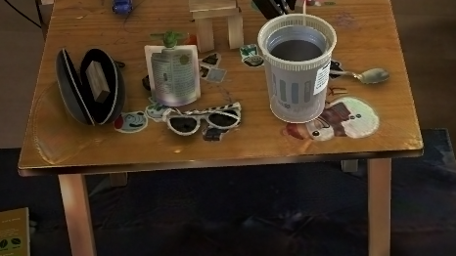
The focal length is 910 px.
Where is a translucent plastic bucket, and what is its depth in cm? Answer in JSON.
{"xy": [284, 86], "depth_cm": 135.8}
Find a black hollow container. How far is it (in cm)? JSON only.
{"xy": [77, 108], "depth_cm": 136.2}
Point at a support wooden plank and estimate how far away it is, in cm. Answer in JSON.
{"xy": [205, 37], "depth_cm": 152.3}
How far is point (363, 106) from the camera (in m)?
1.45
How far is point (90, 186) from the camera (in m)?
2.03
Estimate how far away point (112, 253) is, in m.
1.89
